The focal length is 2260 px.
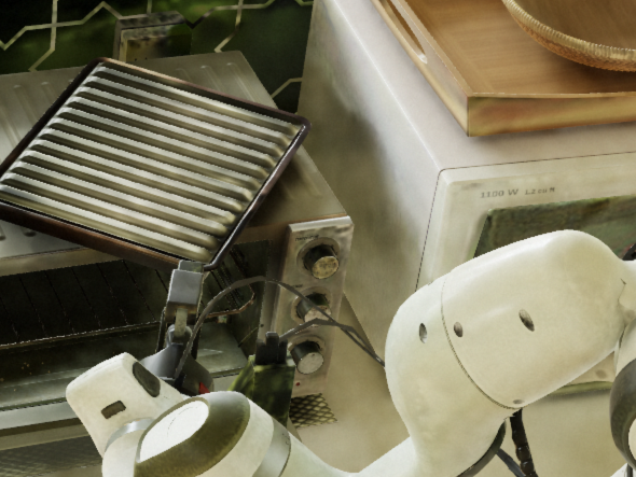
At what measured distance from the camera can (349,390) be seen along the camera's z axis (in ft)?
7.753

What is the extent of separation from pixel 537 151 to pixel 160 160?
0.370m

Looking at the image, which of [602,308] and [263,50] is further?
[263,50]

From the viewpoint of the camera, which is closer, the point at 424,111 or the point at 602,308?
the point at 602,308

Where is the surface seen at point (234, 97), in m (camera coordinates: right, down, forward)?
(-0.084, -0.141, 2.265)

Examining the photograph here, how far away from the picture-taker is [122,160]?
7.058 feet

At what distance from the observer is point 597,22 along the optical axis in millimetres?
2393

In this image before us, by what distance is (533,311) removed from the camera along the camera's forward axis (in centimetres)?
153.8

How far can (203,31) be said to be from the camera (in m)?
2.533

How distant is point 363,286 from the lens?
94.29 inches

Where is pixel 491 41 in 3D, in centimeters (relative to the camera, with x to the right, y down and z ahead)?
(18.0, -20.6, 235.7)

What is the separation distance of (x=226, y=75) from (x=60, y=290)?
28.0 centimetres

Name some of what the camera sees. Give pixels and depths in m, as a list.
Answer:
- ribbed baking tray (113, 164): 2.140 m
- wooden bowl (554, 0): 2.407 m

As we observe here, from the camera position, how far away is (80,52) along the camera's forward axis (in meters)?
2.487

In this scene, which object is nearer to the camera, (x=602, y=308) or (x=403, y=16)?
(x=602, y=308)

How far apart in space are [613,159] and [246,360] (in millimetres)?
416

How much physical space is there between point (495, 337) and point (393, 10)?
2.912ft

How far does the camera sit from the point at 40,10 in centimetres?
243.4
